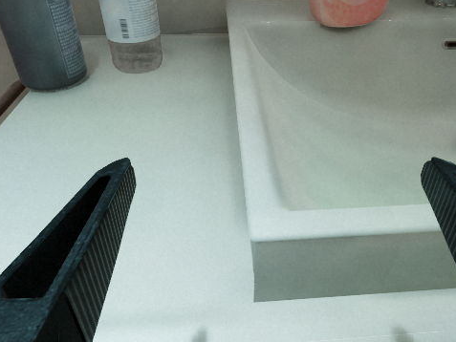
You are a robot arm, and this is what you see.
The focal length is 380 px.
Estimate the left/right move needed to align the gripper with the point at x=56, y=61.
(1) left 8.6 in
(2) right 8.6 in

1

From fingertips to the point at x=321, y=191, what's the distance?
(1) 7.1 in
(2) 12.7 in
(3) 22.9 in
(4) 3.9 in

1

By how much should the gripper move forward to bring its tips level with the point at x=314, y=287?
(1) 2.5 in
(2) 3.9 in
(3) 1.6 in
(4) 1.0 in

3

